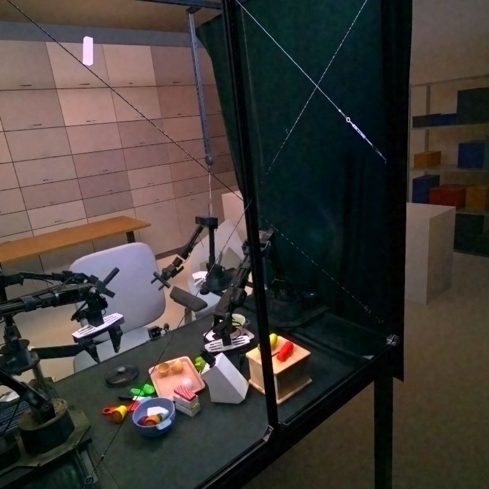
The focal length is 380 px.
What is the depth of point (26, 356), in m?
1.44
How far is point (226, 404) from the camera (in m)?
1.16
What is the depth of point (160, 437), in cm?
106.2
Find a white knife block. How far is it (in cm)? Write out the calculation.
Location: (233, 392)
Opposite edges: (210, 394), (238, 370)
Span in pixels = √((238 − 210)² + (394 − 370)²) = 37 px
True span ≈ 11.1 cm
Depth = focal length × true span / span in pixels = 380 × 11.1 / 37 = 114.0 cm
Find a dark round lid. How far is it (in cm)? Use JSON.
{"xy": [128, 374], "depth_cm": 133.6}
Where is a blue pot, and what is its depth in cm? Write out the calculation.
Location: (151, 432)
Opposite edges: (132, 415), (174, 418)
Span in pixels = √((174 − 132)² + (418 − 415)²) = 42 px
True span ≈ 12.3 cm
Depth = focal length × true span / span in pixels = 380 × 12.3 / 42 = 111.3 cm
